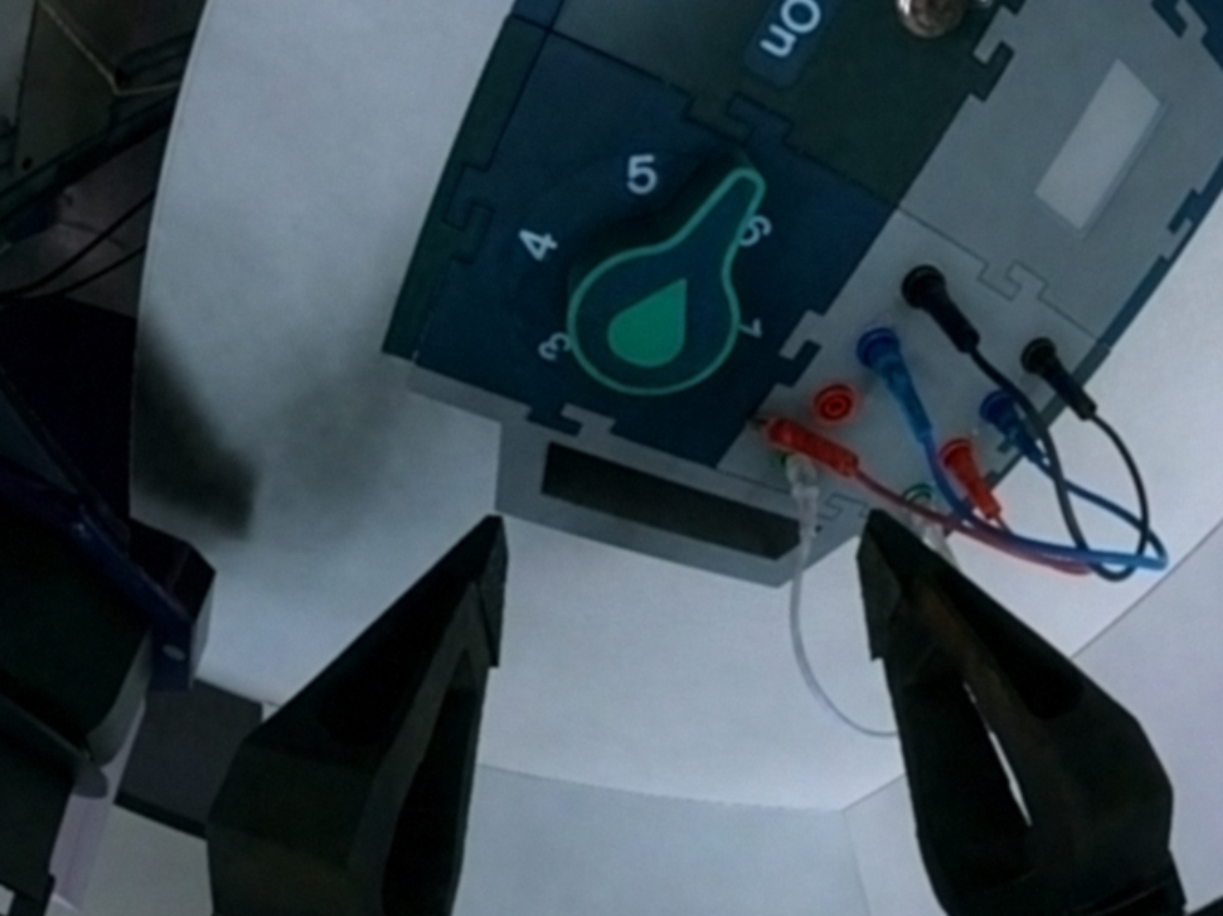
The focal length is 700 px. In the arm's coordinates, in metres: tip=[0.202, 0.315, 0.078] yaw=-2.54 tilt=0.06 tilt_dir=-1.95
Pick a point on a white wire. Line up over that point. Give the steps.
White wire: at (803, 664)
Spot straight below the gripper: (659, 371)
Offset right in the image ≈ 0.037 m
Offset up in the image ≈ -0.062 m
Image right, in the arm's axes = (cos(yaw), sin(yaw)) = (cos(-2.54), sin(-2.54)) = (-0.824, -0.566)
Image up, in the arm's axes = (-sin(yaw), cos(yaw)) = (0.566, -0.824)
Move = offset right · image right + offset up · image up = 0.037 · (-0.824, -0.566) + (-0.062) · (0.566, -0.824) = (-0.066, 0.030) m
New position = tip + move = (0.202, 0.315) + (-0.066, 0.030) = (0.136, 0.345) m
Length of the move = √((-0.066)² + 0.030²) = 0.072 m
Lined up to begin with (within 0.02 m)? 0.072 ≥ 0.02, so no
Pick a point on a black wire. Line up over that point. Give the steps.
Black wire: at (975, 354)
Spot straight below the gripper: (659, 371)
Offset right in the image ≈ 0.074 m
Offset up in the image ≈ 0.017 m
Image right, in the arm's axes = (cos(yaw), sin(yaw)) = (cos(-2.54), sin(-2.54)) = (-0.824, -0.566)
Image up, in the arm's axes = (-sin(yaw), cos(yaw)) = (0.566, -0.824)
Move = offset right · image right + offset up · image up = 0.074 · (-0.824, -0.566) + 0.017 · (0.566, -0.824) = (-0.051, -0.056) m
New position = tip + move = (0.202, 0.315) + (-0.051, -0.056) = (0.151, 0.259) m
Length of the move = √((-0.051)² + (-0.056)²) = 0.076 m
Lined up to begin with (within 0.02 m)? 0.076 ≥ 0.02, so no
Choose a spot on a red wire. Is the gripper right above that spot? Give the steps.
Red wire: at (926, 513)
Spot straight below the gripper: (659, 371)
Offset right in the image ≈ 0.060 m
Offset up in the image ≈ -0.012 m
Image right, in the arm's axes = (cos(yaw), sin(yaw)) = (cos(-2.54), sin(-2.54)) = (-0.824, -0.566)
Image up, in the arm's axes = (-sin(yaw), cos(yaw)) = (0.566, -0.824)
Move = offset right · image right + offset up · image up = 0.060 · (-0.824, -0.566) + (-0.012) · (0.566, -0.824) = (-0.056, -0.024) m
New position = tip + move = (0.202, 0.315) + (-0.056, -0.024) = (0.146, 0.291) m
Length of the move = √((-0.056)² + (-0.024)²) = 0.061 m
Lined up (within 0.02 m)? 0.061 ≥ 0.02, so no
